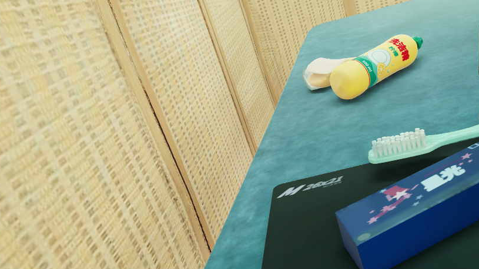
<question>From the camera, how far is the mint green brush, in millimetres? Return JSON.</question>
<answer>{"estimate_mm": 452}</answer>
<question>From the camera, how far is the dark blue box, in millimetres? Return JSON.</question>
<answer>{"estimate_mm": 350}</answer>
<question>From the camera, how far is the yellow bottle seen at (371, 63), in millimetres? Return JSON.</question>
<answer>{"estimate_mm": 705}</answer>
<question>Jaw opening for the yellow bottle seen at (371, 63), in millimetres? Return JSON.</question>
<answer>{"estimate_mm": 56}</answer>
